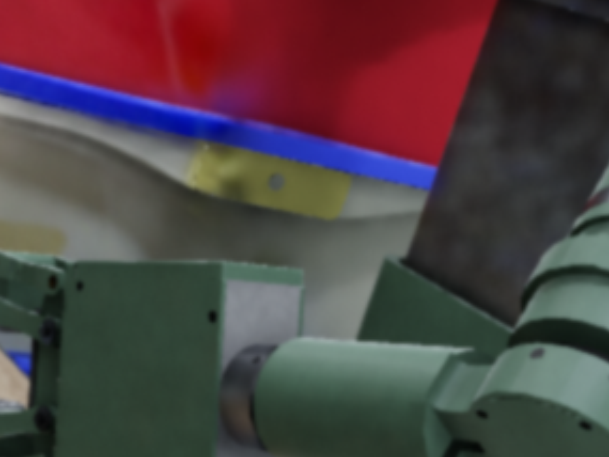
> Is the distance from the camera to the spot at pixel (449, 163) greater than the distance to the spot at pixel (334, 193)?
A. Yes
B. No
B
> Less than 200 cm between the lens and the spot at pixel (300, 120)?
A. Yes
B. No
A
> Compute the depth of the spot at pixel (227, 65) in camera coordinates.
A. 102.2 cm
B. 60.0 cm
C. 296.5 cm
D. 174.1 cm
A
> Determine the distance from the spot at pixel (449, 163) to the spot at pixel (300, 120).
A. 33.2 cm
B. 61.5 cm
C. 210.6 cm
D. 113.8 cm
A
> Can you tell how far the spot at pixel (285, 257) is from the camera?
A. 64.6 cm
B. 112.5 cm
B
> Which object, the spot at pixel (7, 212) or the spot at pixel (511, 387), has more distance to the camera?
A. the spot at pixel (511, 387)
B. the spot at pixel (7, 212)
B
> What is the direct line distance between the spot at pixel (334, 193) and the spot at pixel (285, 257)?
A. 3.7 cm
B. 1.8 cm
C. 0.9 cm
D. 7.4 cm
D
